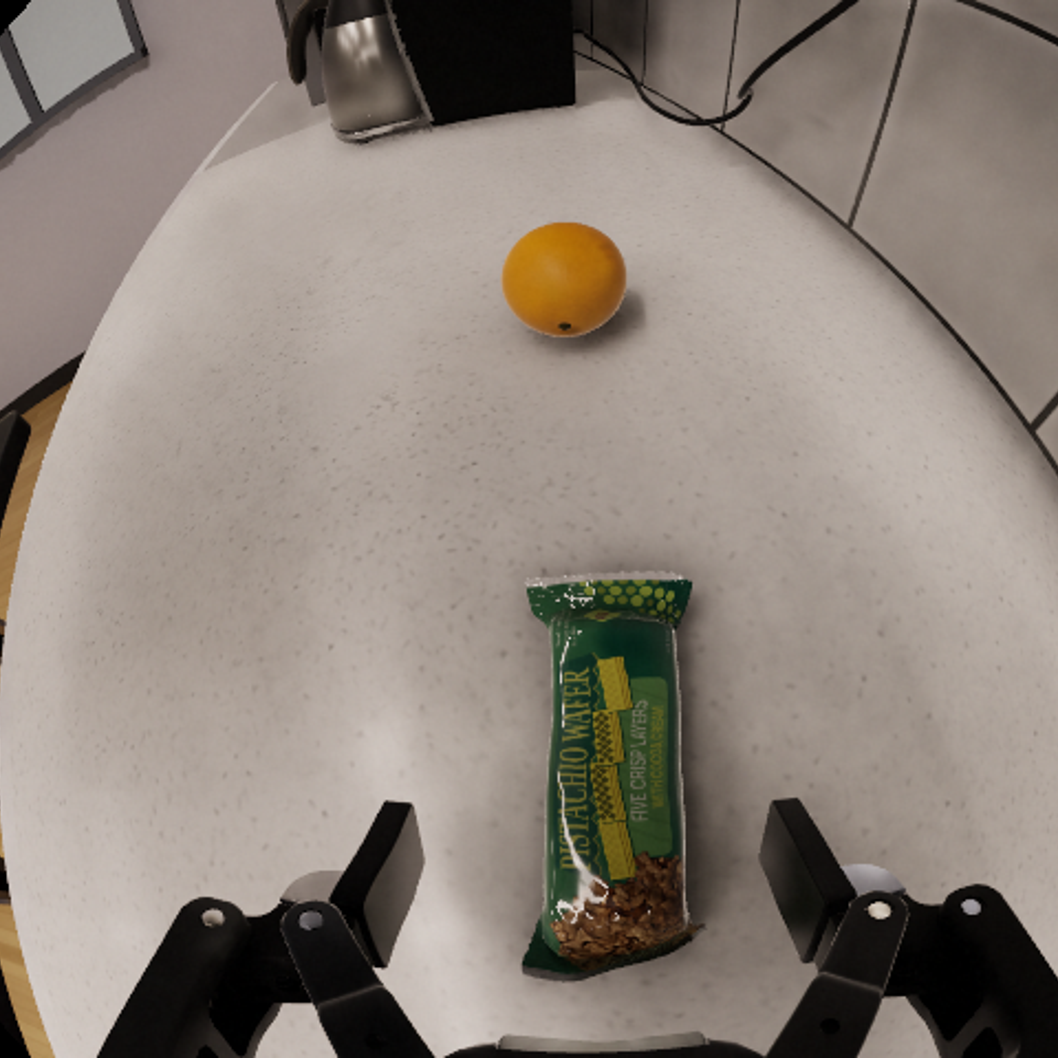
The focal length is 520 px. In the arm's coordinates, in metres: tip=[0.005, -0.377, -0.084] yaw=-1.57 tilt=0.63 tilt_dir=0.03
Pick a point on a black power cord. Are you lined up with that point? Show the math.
Black power cord: pixel (796, 42)
Going straight down, the gripper lands at: (593, 806)
Gap right in the image ~ 0.120 m
Gap up in the image ~ 0.339 m
Image right, in the arm's axes = (cos(yaw), sin(yaw)) = (cos(-1.57), sin(-1.57)) = (0.001, -1.000)
Image up, in the arm's axes = (-sin(yaw), cos(yaw)) = (1.000, 0.001)
Move = gap right * image right + gap up * image up = 0.120 * (0.001, -1.000) + 0.339 * (1.000, 0.001) = (0.339, -0.120) m
Goal = tip + move = (0.005, -0.377) + (0.339, -0.120) = (0.344, -0.497) m
Length of the move = sqrt(0.339**2 + (-0.120)**2) = 0.360 m
Lined up (within 0.02 m)? 0.360 >= 0.02, so no
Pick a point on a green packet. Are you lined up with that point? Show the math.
Green packet: pixel (616, 792)
Going straight down, the gripper lands at: (593, 806)
Gap right in the image ~ 0.007 m
Gap up in the image ~ 0.004 m
Image right, in the arm's axes = (cos(yaw), sin(yaw)) = (cos(-1.57), sin(-1.57)) = (0.001, -1.000)
Image up, in the arm's axes = (-sin(yaw), cos(yaw)) = (1.000, 0.001)
Move = gap right * image right + gap up * image up = 0.007 * (0.001, -1.000) + 0.004 * (1.000, 0.001) = (0.004, -0.007) m
Goal = tip + move = (0.005, -0.377) + (0.004, -0.007) = (0.009, -0.384) m
Length of the move = sqrt(0.004**2 + (-0.007)**2) = 0.008 m
Lined up (within 0.02 m)? 0.008 < 0.02, so yes
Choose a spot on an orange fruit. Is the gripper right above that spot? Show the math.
Orange fruit: pixel (574, 287)
Going straight down, the gripper lands at: (593, 806)
Gap right in the image ~ -0.007 m
Gap up in the image ~ 0.198 m
Image right, in the arm's axes = (cos(yaw), sin(yaw)) = (cos(-1.57), sin(-1.57)) = (0.001, -1.000)
Image up, in the arm's axes = (-sin(yaw), cos(yaw)) = (1.000, 0.001)
Move = gap right * image right + gap up * image up = -0.007 * (0.001, -1.000) + 0.198 * (1.000, 0.001) = (0.198, 0.007) m
Goal = tip + move = (0.005, -0.377) + (0.198, 0.007) = (0.203, -0.370) m
Length of the move = sqrt(0.198**2 + 0.007**2) = 0.198 m
Lined up (within 0.02 m)? 0.198 >= 0.02, so no
